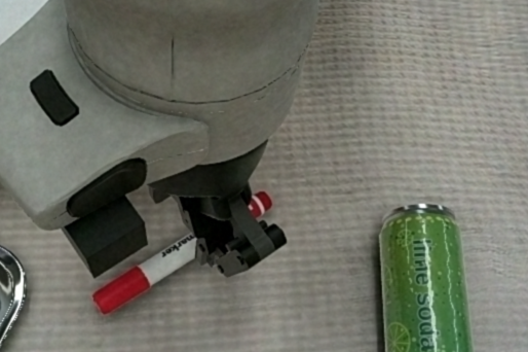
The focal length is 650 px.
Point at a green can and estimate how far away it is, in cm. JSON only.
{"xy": [413, 291], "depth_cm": 42.0}
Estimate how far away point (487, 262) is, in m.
0.486
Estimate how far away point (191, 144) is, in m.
0.229
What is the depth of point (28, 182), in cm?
21.9
